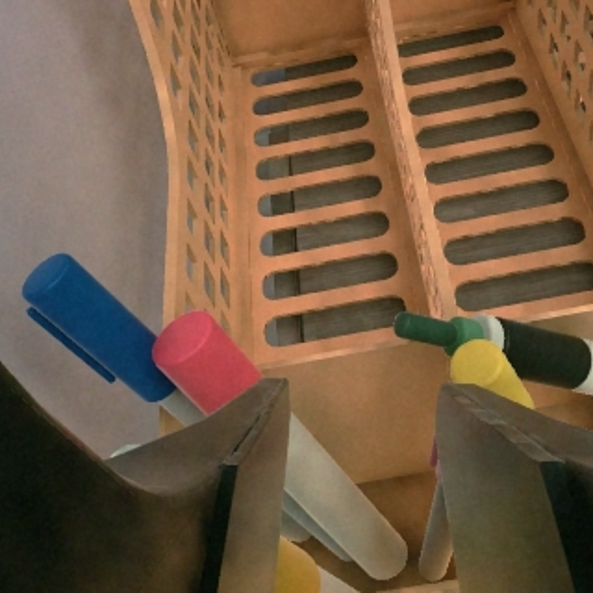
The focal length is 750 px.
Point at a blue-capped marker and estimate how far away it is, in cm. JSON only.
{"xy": [54, 286], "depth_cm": 16.3}
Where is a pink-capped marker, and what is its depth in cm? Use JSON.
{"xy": [306, 475], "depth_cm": 20.6}
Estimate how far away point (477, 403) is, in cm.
10.7
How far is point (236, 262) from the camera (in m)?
0.327
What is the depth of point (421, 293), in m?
0.308
